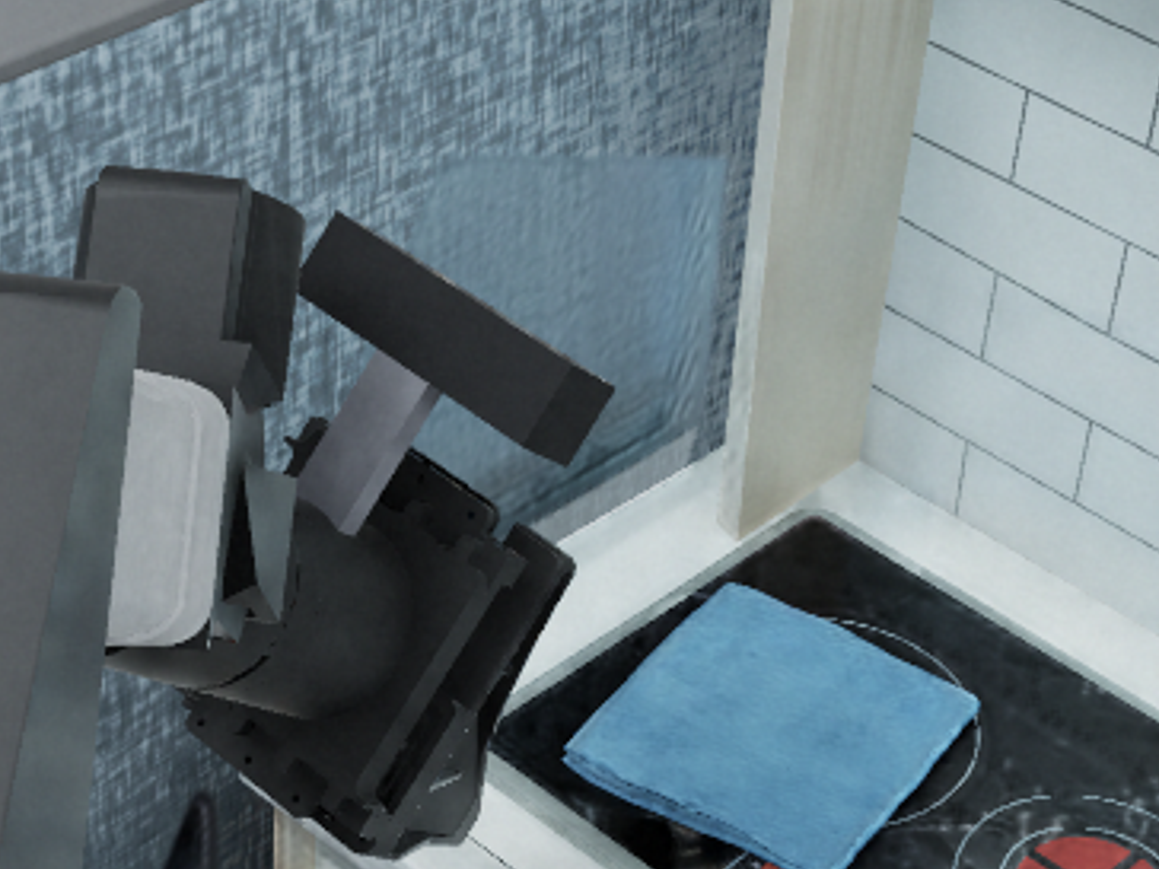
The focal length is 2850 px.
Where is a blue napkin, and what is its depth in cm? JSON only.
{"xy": [714, 743], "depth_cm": 95.8}
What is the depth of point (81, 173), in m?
0.892
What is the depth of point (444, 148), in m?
1.024
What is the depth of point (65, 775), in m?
0.406
